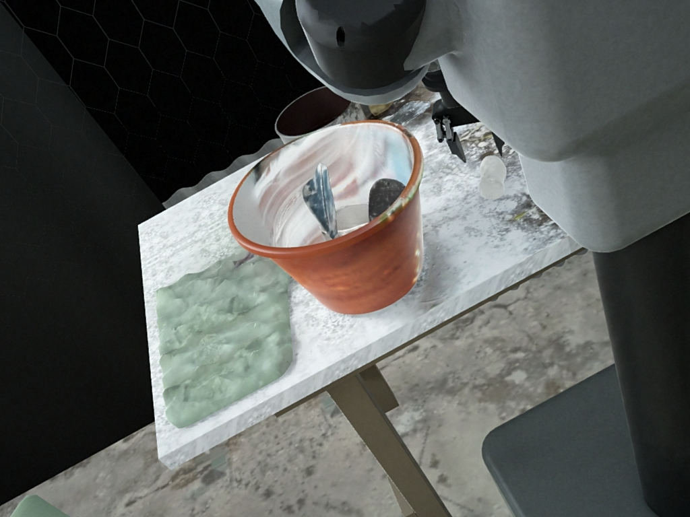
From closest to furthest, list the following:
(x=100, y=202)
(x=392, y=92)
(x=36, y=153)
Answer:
(x=392, y=92) < (x=36, y=153) < (x=100, y=202)

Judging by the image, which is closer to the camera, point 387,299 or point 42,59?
point 387,299

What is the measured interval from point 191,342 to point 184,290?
0.449 ft

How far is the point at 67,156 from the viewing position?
1630 mm

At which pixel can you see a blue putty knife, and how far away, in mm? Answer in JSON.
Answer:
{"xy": [324, 213], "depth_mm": 973}

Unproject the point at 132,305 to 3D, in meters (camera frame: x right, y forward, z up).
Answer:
(-0.637, 1.928, -0.140)

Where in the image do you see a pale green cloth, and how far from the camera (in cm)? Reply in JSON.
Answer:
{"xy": [244, 309], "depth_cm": 103.6}

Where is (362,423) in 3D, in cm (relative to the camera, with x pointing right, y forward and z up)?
(3.1, 111.7, -28.6)

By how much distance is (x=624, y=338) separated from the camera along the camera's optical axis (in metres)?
0.825

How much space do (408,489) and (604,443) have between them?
0.404 meters

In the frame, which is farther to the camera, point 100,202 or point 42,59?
point 100,202

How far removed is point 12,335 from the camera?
1871mm

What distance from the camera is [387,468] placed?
1215mm

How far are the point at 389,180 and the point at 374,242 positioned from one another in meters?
0.171

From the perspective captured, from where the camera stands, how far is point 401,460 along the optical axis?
47.82 inches

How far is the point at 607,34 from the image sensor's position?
1.537 feet

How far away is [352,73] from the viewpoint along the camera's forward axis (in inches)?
19.87

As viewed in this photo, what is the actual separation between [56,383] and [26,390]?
8.9 cm

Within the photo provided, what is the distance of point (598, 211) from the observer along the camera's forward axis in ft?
2.012
